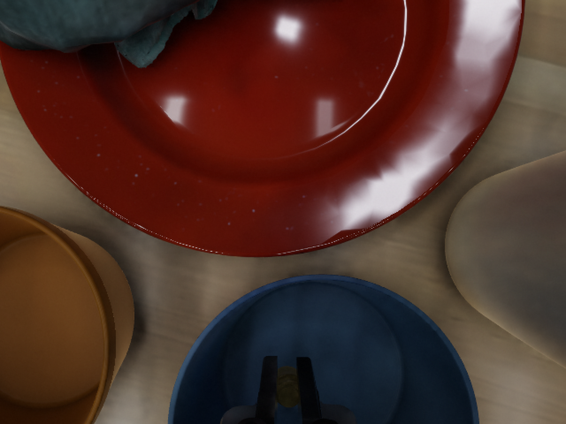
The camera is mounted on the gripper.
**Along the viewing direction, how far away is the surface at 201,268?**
177 mm

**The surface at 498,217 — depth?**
124 mm

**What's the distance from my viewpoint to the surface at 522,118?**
175 mm

